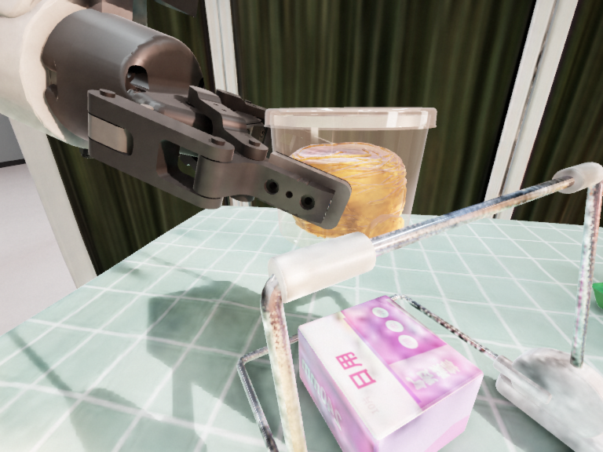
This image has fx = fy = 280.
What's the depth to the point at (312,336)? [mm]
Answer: That's 150 mm.
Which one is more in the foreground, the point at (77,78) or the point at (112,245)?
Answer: The nearer one is the point at (77,78).
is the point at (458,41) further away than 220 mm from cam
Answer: Yes.
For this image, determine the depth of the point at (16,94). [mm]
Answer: The depth is 140 mm.
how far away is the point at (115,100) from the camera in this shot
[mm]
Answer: Roughly 103 mm.
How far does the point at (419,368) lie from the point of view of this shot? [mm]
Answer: 131 mm from the camera.
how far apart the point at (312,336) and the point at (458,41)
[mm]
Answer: About 607 mm apart.
